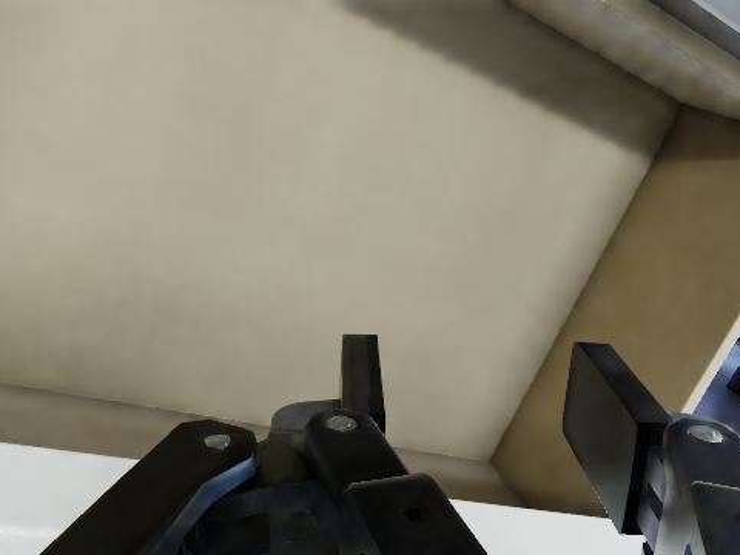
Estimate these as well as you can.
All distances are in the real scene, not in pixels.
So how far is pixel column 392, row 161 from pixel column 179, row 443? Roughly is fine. approx. 12 inches
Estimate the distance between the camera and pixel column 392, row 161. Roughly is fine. approx. 16 inches
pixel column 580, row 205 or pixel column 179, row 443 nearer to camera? pixel column 179, row 443
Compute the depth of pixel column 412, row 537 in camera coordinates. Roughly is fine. approx. 4 inches
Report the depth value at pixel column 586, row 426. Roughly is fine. approx. 6 inches
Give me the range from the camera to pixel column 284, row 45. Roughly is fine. approx. 14 inches
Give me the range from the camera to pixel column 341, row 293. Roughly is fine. approx. 17 inches
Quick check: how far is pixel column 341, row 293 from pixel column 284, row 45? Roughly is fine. approx. 5 inches
